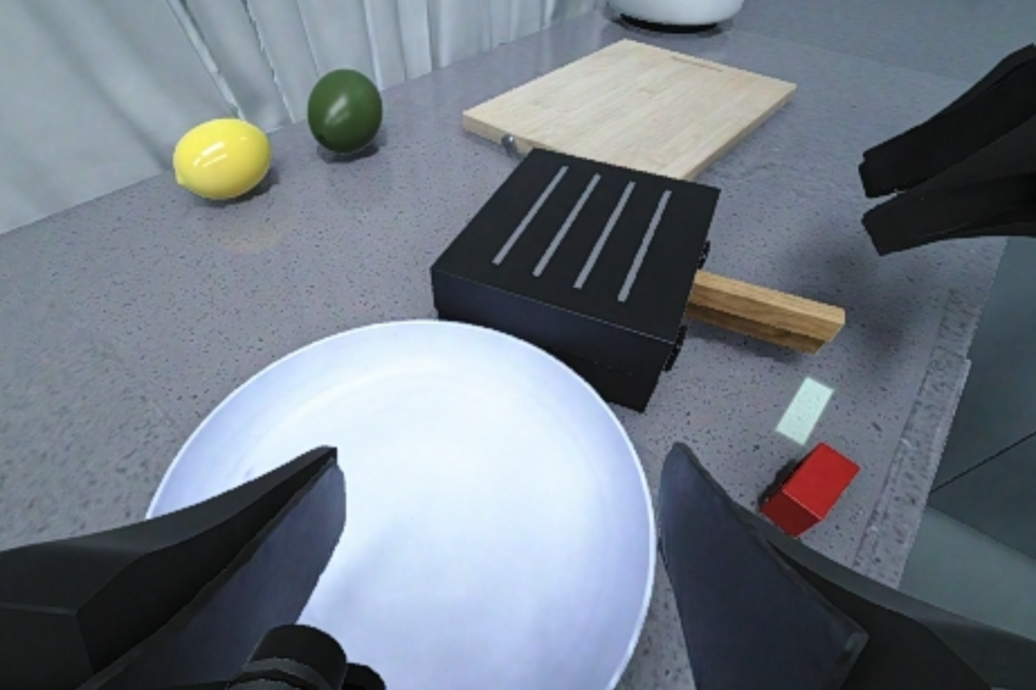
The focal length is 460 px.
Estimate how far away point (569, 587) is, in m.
0.207
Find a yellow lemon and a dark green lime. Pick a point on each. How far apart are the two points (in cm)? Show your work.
Yellow lemon: pixel (219, 176), depth ≈ 37.6 cm
Dark green lime: pixel (349, 120), depth ≈ 41.7 cm
Offset across the image ≈ 11.7 cm
Depth offset = 41.7 - 37.6 = 4.1 cm
Straight-line distance = √(offset across the image² + depth offset²) = √(11.7² + 4.1²) = 12.4 cm
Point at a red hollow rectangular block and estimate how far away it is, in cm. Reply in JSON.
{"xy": [830, 479], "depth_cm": 22.1}
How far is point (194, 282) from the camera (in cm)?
34.1
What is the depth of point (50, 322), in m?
0.314
